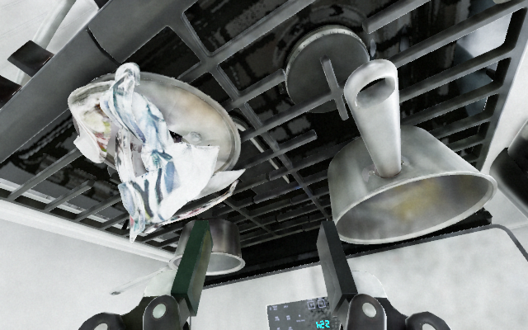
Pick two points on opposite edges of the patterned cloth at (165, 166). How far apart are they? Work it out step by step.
Physical size: about 15.8 cm
Opposite edges: (114, 77), (193, 215)
Size in the image = sqrt((193 - 114)^2 + (215 - 77)^2) = 159 px
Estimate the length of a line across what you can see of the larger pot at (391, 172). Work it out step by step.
Physical size: about 16.1 cm
Opposite edges: (332, 214), (427, 131)
Size in the image = sqrt((427 - 332)^2 + (214 - 131)^2) = 126 px
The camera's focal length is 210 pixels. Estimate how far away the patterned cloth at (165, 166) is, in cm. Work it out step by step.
Depth = focal length * physical size / size in the image = 210 * 15.8 / 159 = 20.9 cm
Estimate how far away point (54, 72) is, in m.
0.212
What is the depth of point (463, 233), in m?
0.403
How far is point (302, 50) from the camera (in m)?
0.243
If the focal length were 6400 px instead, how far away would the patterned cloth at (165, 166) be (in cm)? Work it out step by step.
Depth = focal length * physical size / size in the image = 6400 * 15.8 / 159 = 636.0 cm
